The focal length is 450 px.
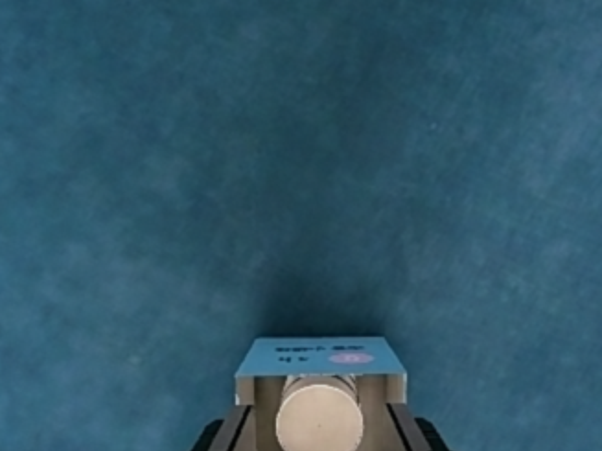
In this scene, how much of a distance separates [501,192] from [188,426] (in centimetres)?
22.4

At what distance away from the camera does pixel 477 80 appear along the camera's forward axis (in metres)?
0.254

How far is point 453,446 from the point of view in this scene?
9.70 inches

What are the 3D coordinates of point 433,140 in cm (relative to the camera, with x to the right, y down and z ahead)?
(7.2, -4.0, 25.3)

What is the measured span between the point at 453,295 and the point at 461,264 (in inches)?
0.71

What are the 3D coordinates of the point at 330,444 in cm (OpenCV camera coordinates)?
(1.4, 9.9, 18.4)

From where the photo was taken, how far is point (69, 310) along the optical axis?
259 mm

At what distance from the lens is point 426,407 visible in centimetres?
24.8

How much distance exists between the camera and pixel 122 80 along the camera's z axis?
261mm

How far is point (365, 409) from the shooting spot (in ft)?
0.746

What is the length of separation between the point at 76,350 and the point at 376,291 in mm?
178

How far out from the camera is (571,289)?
0.247m

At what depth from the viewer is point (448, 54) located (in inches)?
10.03
